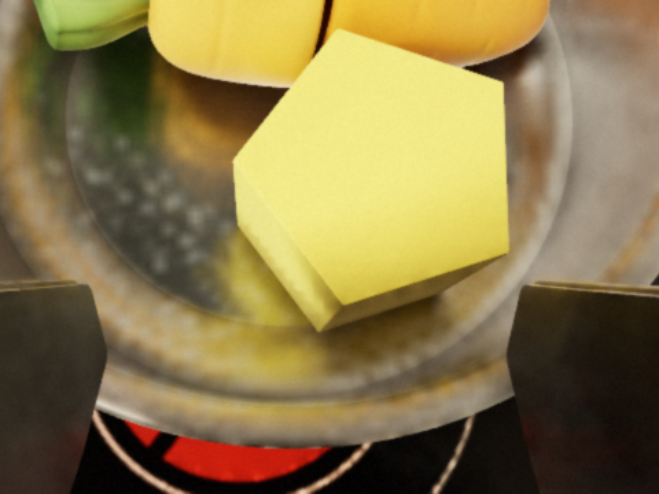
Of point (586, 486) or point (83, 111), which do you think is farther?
point (83, 111)

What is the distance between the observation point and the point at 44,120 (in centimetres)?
15.1

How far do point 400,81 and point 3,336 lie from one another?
0.233ft

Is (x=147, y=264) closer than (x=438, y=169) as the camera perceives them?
No

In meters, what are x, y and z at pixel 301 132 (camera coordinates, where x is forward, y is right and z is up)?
(0.112, -0.004, 0.016)

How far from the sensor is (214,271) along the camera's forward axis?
14.9 centimetres

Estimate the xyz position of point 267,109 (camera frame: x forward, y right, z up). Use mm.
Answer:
(156, -12, 27)

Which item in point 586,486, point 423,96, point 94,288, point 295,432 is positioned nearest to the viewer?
point 586,486

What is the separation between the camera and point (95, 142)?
0.152 metres

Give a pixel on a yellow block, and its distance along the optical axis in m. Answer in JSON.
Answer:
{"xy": [343, 206], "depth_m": 0.111}

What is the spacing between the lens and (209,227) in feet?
0.494

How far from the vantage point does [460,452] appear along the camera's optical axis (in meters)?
0.148

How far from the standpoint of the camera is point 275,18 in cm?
12.4

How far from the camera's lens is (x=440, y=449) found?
0.148 m

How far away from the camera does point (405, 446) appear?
14.8cm

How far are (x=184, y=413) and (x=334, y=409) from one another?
0.018 metres

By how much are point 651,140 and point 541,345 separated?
0.185 ft

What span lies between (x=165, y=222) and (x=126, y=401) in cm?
6.2
